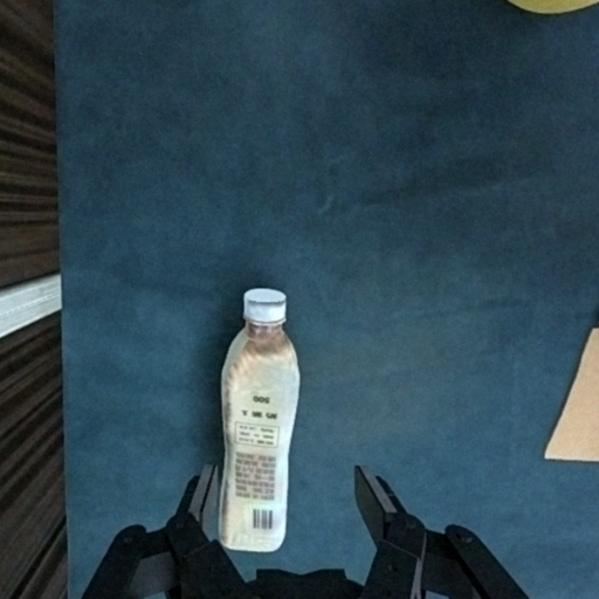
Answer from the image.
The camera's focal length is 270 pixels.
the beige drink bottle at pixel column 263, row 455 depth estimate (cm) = 20.9
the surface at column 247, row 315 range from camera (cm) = 18.7
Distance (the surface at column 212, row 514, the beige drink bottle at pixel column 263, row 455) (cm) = 6.8
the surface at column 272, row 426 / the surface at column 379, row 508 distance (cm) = 8.6
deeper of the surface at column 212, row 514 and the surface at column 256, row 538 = surface at column 256, row 538
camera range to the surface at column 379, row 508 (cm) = 13.8
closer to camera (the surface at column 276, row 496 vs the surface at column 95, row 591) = surface at column 95, row 591
